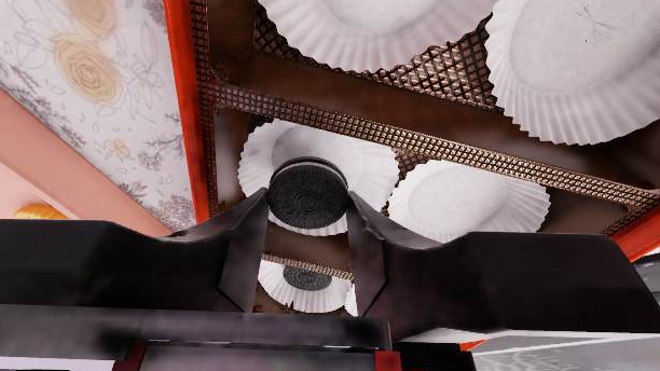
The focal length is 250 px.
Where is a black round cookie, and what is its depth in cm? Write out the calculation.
Pixel: (308, 194)
Opposite edges: (267, 193), (349, 193)
Apparent span = 349 - 267 = 82 px
True span ~ 4.4 cm
Distance from the camera = focal length * true span / apparent span = 250 * 4.4 / 82 = 13.4 cm
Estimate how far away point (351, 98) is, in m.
0.112
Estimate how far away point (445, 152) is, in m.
0.105
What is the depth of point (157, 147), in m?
0.184
